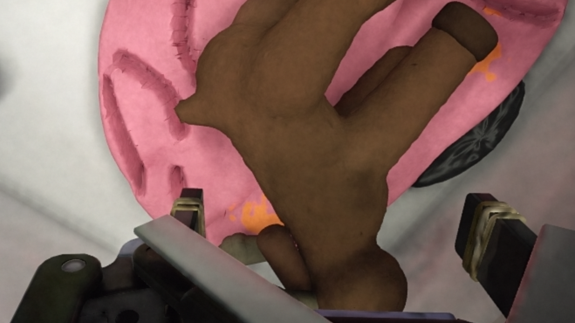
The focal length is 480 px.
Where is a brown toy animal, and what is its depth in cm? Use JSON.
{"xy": [337, 154], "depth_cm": 18.8}
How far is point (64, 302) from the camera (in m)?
0.095
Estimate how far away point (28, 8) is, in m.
0.233
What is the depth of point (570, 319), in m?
0.081
